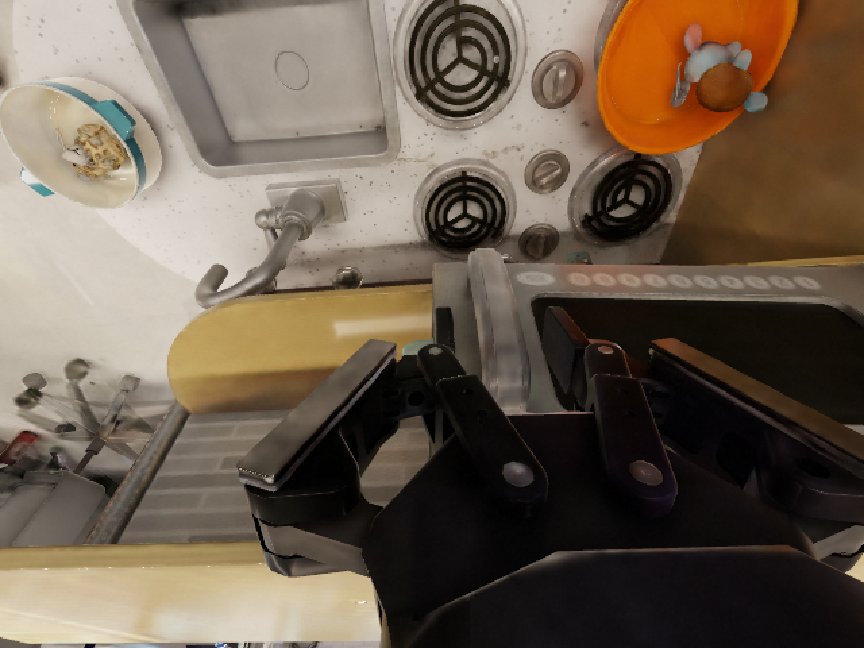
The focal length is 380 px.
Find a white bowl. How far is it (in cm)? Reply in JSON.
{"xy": [33, 108], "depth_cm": 40.0}
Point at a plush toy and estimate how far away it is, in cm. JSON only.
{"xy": [732, 80], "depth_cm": 33.1}
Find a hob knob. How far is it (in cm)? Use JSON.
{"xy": [558, 88], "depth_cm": 38.5}
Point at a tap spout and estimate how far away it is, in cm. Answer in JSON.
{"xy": [209, 299], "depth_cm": 35.4}
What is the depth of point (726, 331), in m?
0.219
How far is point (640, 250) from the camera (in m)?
0.533
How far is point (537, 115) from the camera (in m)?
0.420
